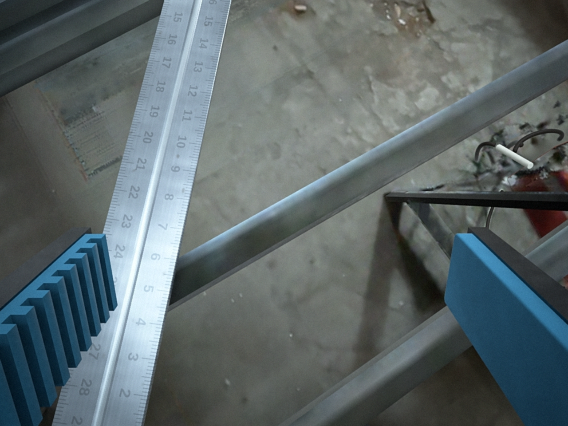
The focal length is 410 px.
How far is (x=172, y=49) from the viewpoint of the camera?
0.150 m

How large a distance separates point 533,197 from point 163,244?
0.637 metres

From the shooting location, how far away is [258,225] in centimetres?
14.1

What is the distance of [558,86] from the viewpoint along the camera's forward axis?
46.60 inches

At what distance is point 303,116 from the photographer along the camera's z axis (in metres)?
1.133

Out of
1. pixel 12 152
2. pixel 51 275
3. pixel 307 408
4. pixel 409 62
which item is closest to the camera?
pixel 51 275

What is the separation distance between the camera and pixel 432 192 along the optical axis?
2.914 feet

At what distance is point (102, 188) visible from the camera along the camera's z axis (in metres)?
1.058

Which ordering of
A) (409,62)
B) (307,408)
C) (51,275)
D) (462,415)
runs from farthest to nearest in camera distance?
(409,62) → (462,415) → (307,408) → (51,275)

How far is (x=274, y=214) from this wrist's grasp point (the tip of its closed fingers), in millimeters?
60

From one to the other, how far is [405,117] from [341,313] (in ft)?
1.862

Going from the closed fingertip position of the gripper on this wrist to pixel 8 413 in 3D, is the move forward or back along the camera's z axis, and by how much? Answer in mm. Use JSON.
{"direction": "back", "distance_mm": 32}

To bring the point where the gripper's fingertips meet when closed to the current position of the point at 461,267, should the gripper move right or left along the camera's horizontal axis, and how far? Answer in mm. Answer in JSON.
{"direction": "right", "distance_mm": 34}

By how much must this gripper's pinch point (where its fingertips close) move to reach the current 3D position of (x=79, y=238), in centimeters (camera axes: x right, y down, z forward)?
(-3.7, -0.6, -0.6)

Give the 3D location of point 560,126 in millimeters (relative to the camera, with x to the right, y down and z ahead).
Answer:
(773, -243, 1147)

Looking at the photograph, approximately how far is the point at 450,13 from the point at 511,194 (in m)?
0.829

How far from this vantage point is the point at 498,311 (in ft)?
0.208

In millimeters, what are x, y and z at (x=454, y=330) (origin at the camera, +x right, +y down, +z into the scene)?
(55, 38, 132)

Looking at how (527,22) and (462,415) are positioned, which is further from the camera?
(527,22)

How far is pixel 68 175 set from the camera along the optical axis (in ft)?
3.497

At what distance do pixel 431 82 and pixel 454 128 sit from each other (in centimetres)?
113.7

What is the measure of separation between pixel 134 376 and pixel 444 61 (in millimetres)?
1290

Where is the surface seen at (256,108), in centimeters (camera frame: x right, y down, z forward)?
(-7.6, -29.1, 113.6)

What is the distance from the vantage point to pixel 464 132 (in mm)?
152

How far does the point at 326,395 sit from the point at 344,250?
35.90 inches

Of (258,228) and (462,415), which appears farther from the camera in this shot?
(462,415)
